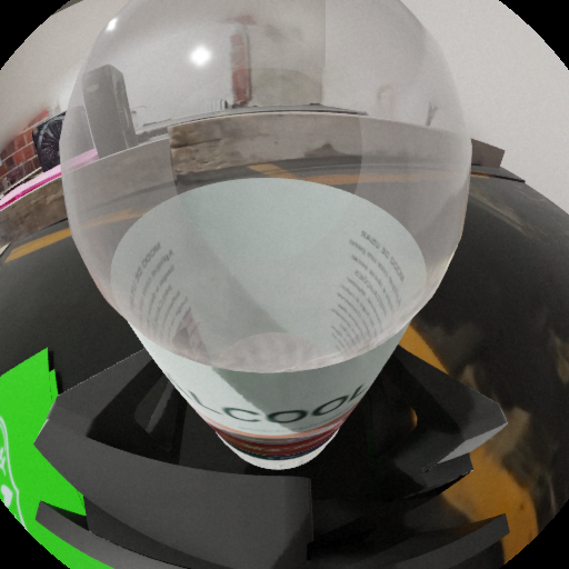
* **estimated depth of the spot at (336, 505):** 5.9 centimeters.
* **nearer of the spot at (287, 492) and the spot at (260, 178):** The spot at (287, 492).
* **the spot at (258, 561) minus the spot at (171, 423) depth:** -6.4 centimeters.
